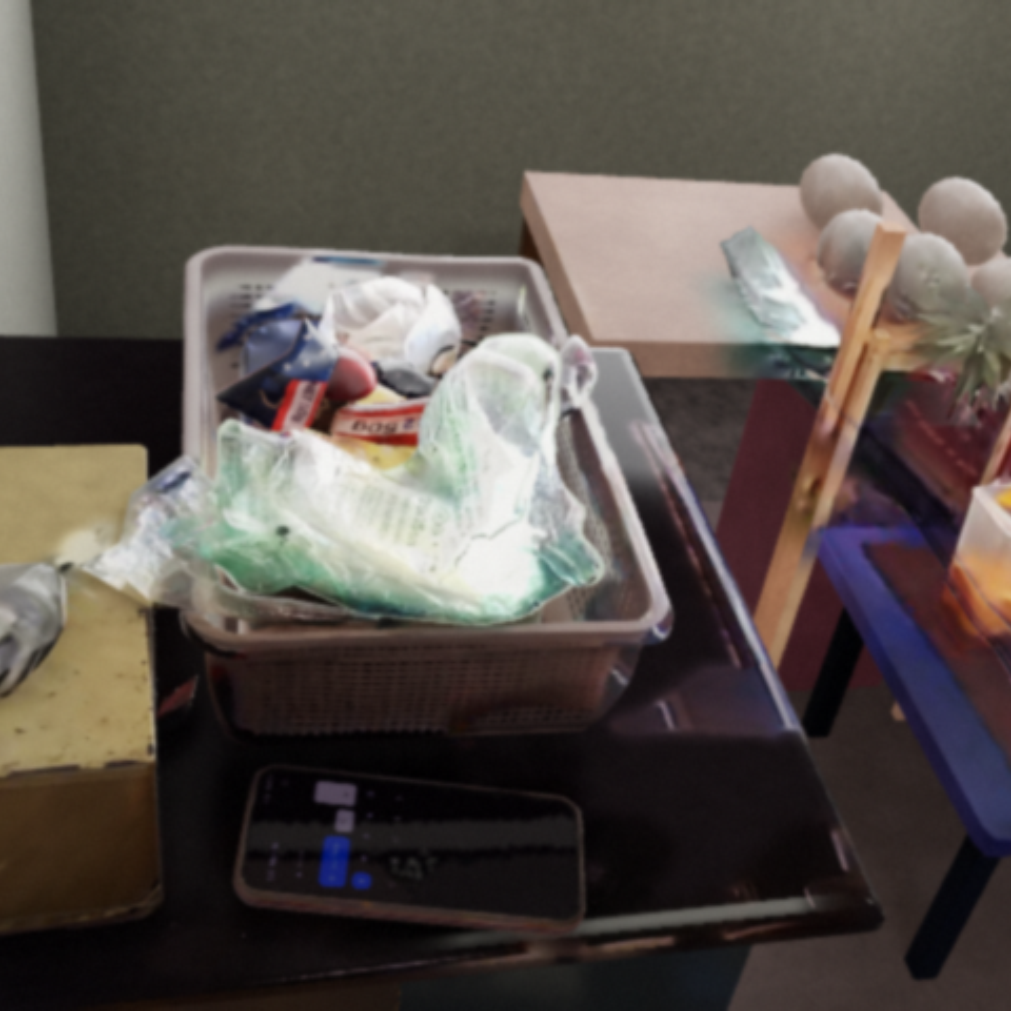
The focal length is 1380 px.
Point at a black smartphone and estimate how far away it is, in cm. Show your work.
Pixel: (308, 837)
Opposite edges: (242, 832), (583, 870)
Apparent size = √((583 - 242)² + (870 - 832)²) = 343 px
Physical size ≈ 16.3 cm
Distance from the camera = focal length · physical size / apparent size = 1380 · 16.3 / 343 = 65.6 cm
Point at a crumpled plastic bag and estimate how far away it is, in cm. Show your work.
Pixel: (323, 531)
Opposite edges: (84, 570), (557, 470)
Apparent size = √((557 - 84)² + (570 - 470)²) = 483 px
Physical size ≈ 23.1 cm
Distance from the camera = focal length · physical size / apparent size = 1380 · 23.1 / 483 = 66.0 cm
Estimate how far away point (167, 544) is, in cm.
65.8
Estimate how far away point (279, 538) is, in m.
0.655
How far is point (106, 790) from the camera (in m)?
0.574
